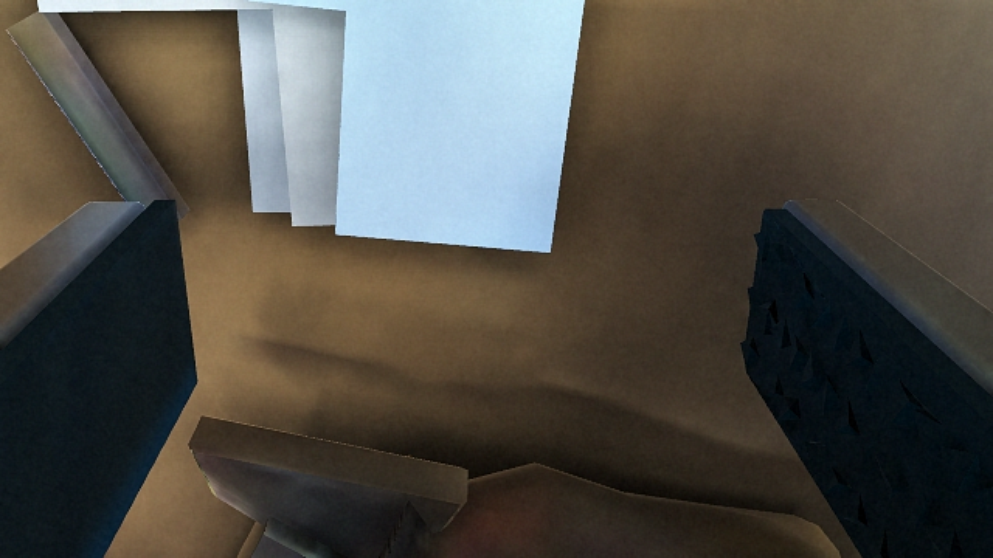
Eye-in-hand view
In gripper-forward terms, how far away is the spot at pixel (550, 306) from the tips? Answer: 8.8 cm
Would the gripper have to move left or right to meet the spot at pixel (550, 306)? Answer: right
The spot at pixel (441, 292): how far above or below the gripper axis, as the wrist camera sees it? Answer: 3.6 cm down
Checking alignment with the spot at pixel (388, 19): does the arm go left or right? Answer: left
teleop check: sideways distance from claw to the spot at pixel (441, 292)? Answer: 0.5 cm left
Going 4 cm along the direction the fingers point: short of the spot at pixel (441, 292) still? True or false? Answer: true
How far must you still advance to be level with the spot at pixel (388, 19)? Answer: 6.8 cm
